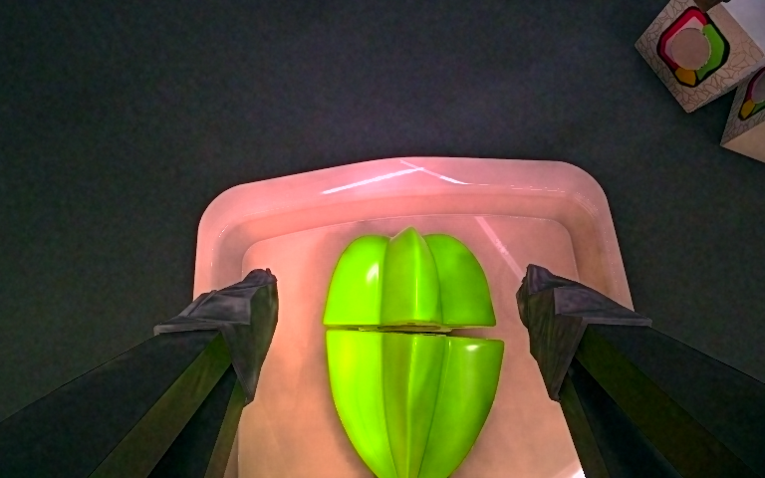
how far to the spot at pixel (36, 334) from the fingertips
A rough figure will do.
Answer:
0.15 m
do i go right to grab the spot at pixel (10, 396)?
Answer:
No
